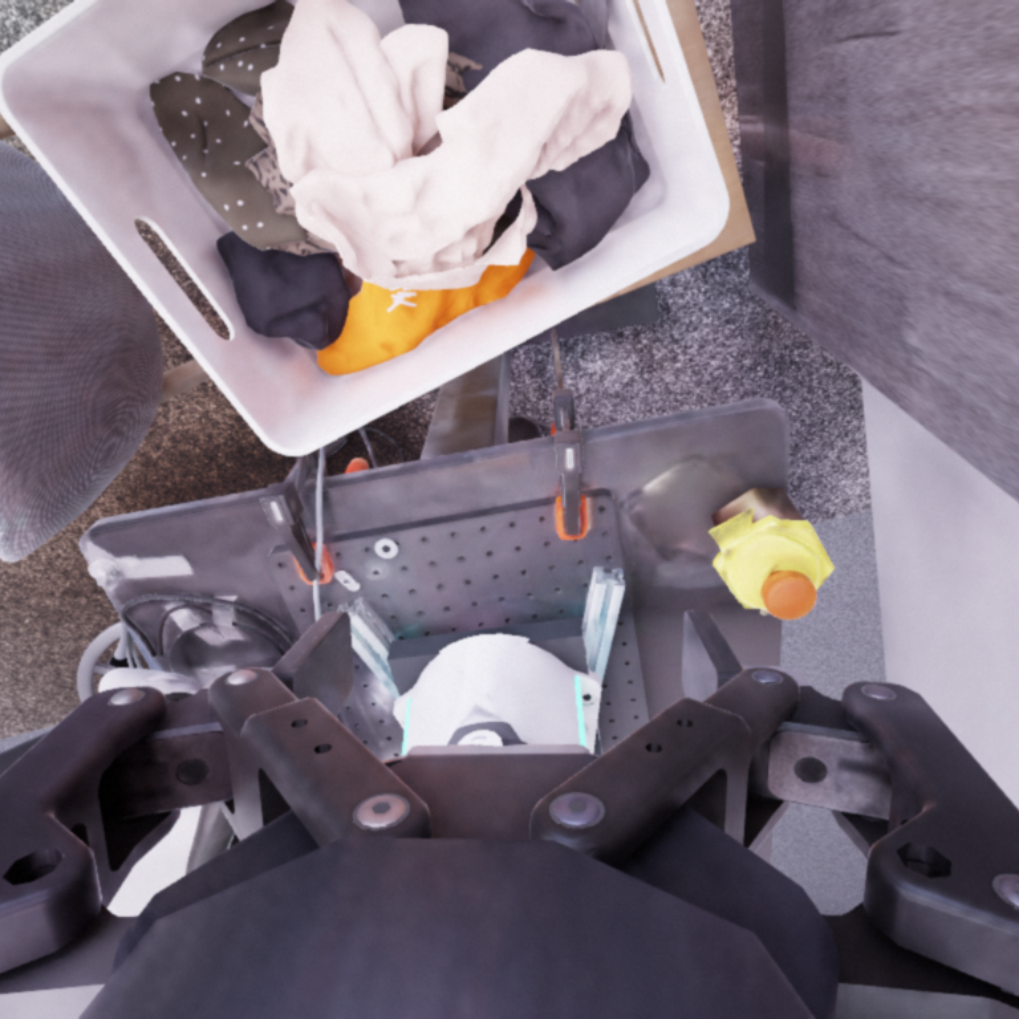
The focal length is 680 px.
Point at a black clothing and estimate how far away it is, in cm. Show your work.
Pixel: (299, 312)
Endpoints: (269, 336), (287, 252)
Size in pixels = √((287 − 269)² + (336 − 252)²) = 86 px
Real size ≈ 7.2 cm
Depth = focal length × real size ÷ size in pixels = 680 × 7.2 ÷ 86 = 56.9 cm
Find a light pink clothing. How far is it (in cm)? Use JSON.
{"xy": [368, 105], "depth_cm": 43.4}
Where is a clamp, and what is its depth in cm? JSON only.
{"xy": [564, 419], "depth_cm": 54.8}
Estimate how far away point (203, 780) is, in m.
0.124
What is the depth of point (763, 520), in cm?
53.2
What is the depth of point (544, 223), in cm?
52.5
